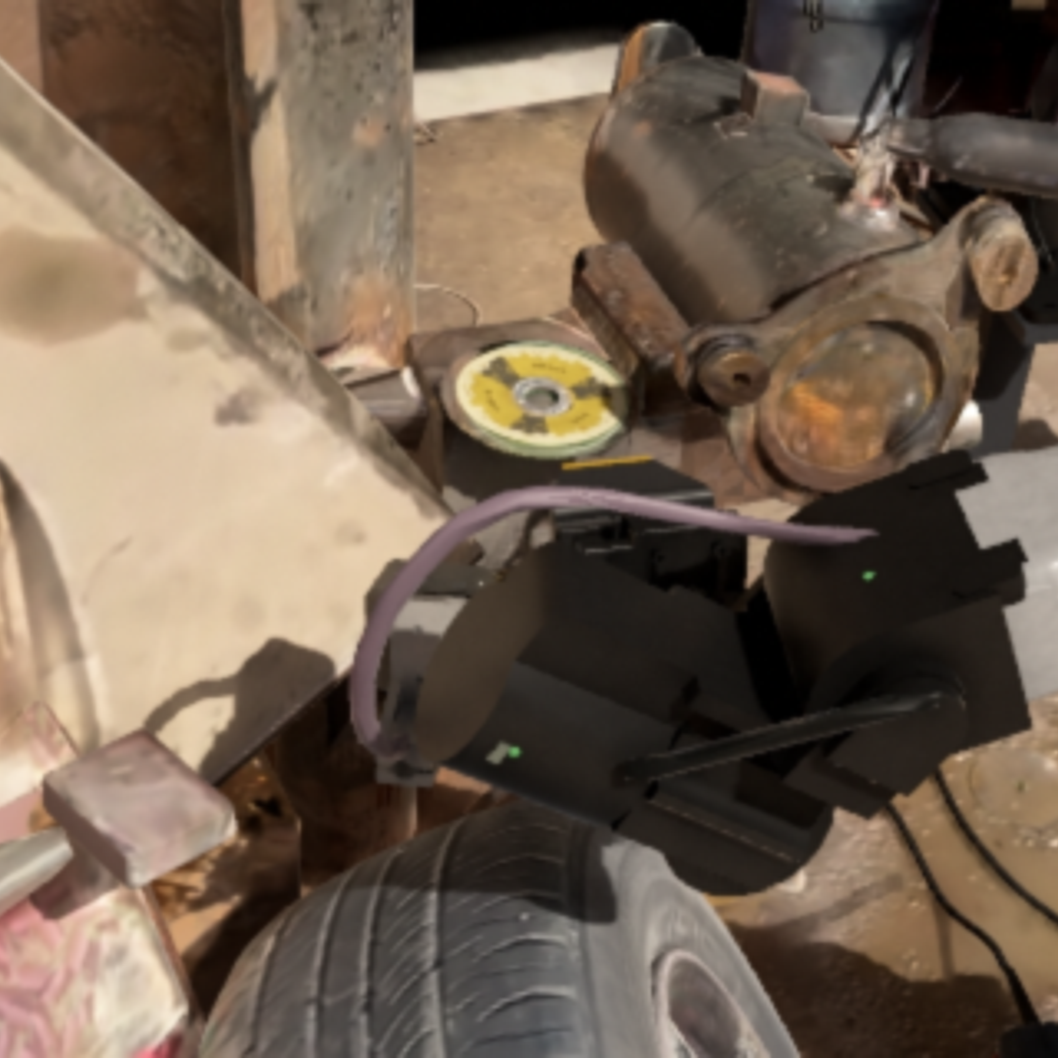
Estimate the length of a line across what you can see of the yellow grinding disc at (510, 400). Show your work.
Actual size ≈ 8.6 cm
Edge pixels: (439, 400), (637, 400)
Size in the image = 637 − 439 = 198 px
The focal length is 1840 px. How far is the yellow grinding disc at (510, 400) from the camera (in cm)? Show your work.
Depth = focal length × actual size ÷ size in the image = 1840 × 8.6 ÷ 198 = 79.9 cm
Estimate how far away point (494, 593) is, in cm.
54.6
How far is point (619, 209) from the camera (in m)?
0.886
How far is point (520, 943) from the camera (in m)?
0.618
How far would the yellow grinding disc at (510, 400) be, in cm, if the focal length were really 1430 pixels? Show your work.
Depth = focal length × actual size ÷ size in the image = 1430 × 8.6 ÷ 198 = 62.1 cm
